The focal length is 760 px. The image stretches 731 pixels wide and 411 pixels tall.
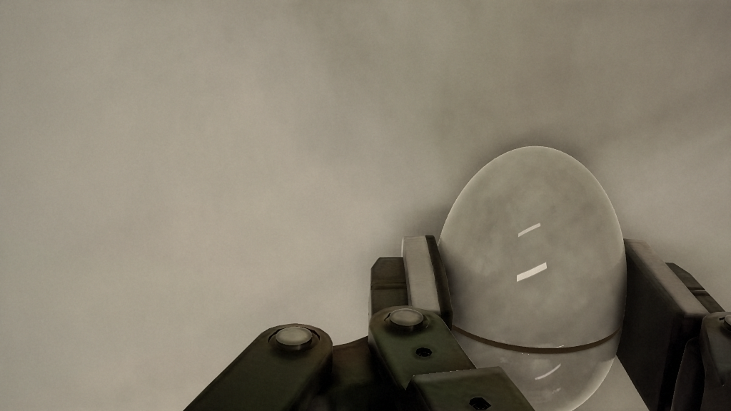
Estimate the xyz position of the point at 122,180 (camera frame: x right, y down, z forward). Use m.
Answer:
(-0.058, -0.006, 0.180)

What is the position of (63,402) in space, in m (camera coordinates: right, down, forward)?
(-0.080, 0.052, 0.202)

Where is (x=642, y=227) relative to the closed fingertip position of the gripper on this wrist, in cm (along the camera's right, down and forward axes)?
(3.4, -1.0, 1.5)

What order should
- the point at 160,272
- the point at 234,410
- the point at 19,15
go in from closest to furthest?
the point at 234,410, the point at 19,15, the point at 160,272

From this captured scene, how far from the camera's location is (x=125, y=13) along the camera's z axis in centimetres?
16.7

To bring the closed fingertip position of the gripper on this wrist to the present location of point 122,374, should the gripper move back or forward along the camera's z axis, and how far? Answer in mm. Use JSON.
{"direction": "forward", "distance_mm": 29}

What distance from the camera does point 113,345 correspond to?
7.71 inches

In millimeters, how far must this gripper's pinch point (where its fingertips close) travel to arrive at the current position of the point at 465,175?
27

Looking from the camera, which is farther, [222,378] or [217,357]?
[217,357]

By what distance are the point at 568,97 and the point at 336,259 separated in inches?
2.64

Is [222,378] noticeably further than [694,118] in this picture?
No

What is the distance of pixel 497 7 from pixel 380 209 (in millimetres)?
54

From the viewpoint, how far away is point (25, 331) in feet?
0.637

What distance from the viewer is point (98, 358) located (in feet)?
0.646

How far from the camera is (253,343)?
0.374 ft

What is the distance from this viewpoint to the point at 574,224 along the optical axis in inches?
5.45

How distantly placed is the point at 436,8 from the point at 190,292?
0.091 meters

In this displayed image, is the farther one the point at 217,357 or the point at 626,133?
the point at 217,357

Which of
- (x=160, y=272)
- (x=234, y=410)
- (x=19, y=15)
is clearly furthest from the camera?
(x=160, y=272)

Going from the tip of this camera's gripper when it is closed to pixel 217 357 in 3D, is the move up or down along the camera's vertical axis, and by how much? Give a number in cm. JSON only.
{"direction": "down", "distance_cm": 2.3}

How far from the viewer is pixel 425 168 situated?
0.588 ft

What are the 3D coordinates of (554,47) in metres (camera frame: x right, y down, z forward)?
(0.042, -0.035, 0.169)

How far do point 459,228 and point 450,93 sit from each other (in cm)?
3.9

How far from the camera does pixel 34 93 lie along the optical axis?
6.81 inches

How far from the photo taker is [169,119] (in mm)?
175

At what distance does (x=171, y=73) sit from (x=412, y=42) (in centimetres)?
5.5

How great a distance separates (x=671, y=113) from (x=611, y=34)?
24 millimetres
